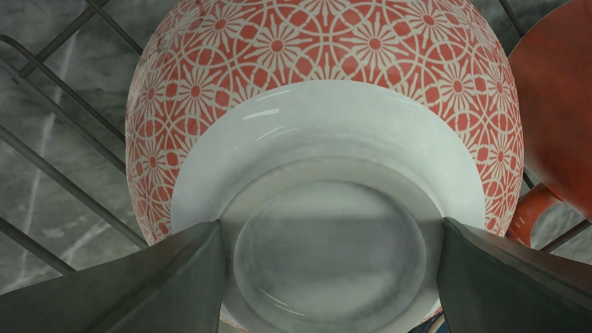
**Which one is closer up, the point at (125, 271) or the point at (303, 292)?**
the point at (125, 271)

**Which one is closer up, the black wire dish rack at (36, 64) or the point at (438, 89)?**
the point at (438, 89)

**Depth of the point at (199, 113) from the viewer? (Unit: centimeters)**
11.2 centimeters

